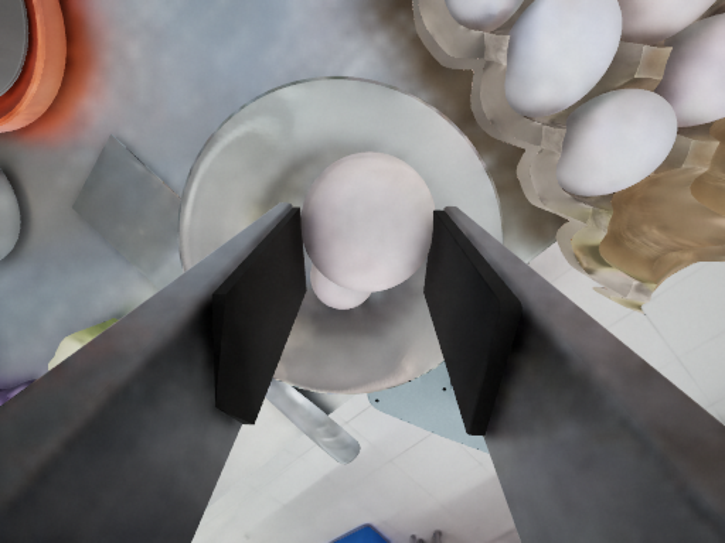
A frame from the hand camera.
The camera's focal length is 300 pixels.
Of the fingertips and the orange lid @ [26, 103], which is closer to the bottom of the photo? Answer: the fingertips
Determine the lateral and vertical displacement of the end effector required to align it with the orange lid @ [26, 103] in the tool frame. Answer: 0.221m left, 0.047m up
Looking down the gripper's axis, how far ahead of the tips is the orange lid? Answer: 0.127m
